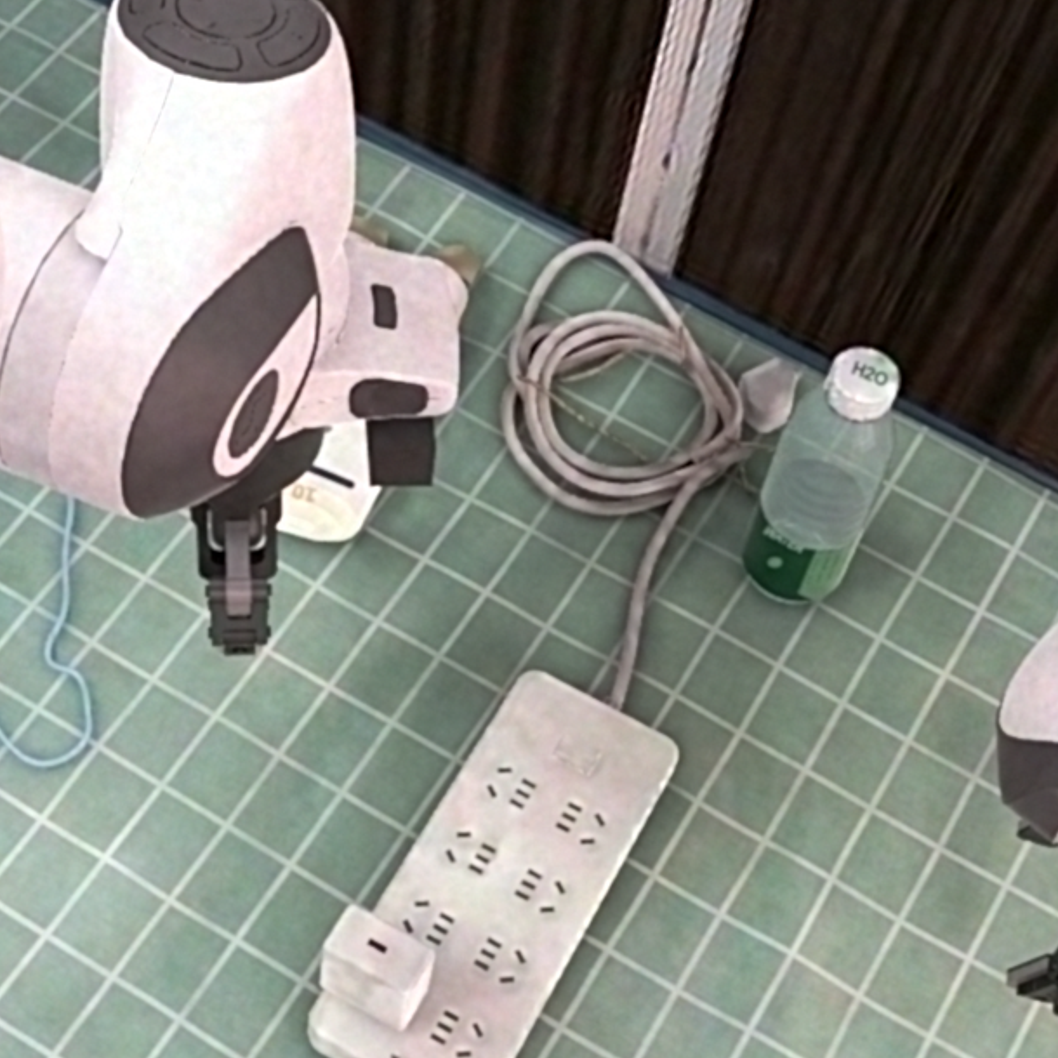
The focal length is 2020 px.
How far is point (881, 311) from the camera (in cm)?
137.7
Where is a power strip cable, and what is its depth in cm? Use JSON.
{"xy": [648, 567], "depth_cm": 109.1}
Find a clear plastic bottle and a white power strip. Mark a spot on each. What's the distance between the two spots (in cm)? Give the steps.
Clear plastic bottle: at (817, 466), depth ~ 99.3 cm
White power strip: at (539, 872), depth ~ 97.1 cm
Offset across the image ~ 24.1 cm
Depth offset = 99.3 - 97.1 = 2.2 cm
Distance = sqrt(offset across the image**2 + depth offset**2) = sqrt(24.1**2 + 2.2**2) = 24.2 cm
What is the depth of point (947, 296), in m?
1.330
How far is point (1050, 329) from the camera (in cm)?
130.1
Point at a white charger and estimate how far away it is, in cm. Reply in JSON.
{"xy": [367, 959], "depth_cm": 88.8}
